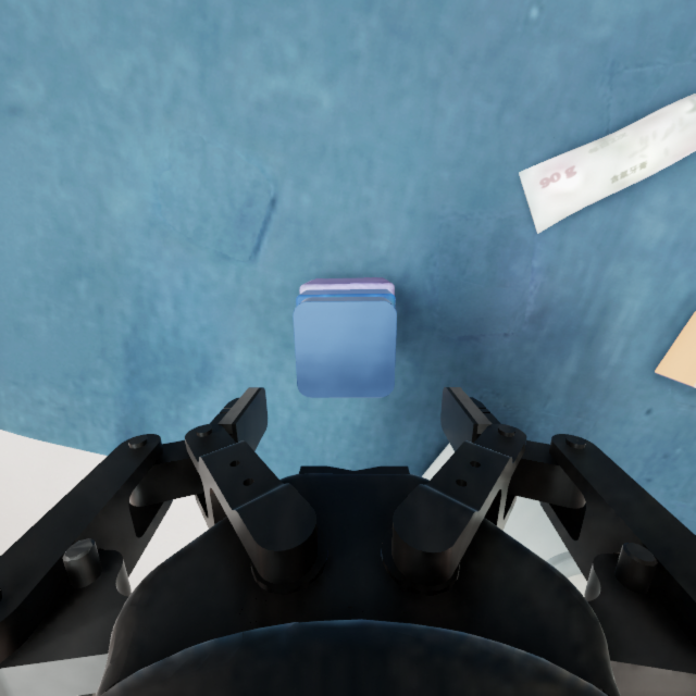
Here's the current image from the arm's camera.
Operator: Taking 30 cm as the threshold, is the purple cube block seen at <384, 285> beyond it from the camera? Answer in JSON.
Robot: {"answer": false}
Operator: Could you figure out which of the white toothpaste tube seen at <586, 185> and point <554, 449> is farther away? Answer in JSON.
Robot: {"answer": "white toothpaste tube seen at <586, 185>"}
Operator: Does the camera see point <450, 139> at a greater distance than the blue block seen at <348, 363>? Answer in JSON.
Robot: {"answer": true}
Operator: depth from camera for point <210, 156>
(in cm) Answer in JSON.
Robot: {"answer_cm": 26.0}
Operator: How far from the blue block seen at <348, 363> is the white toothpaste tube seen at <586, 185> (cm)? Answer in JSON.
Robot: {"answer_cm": 25.7}
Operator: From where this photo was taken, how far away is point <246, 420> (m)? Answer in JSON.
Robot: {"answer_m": 0.120}
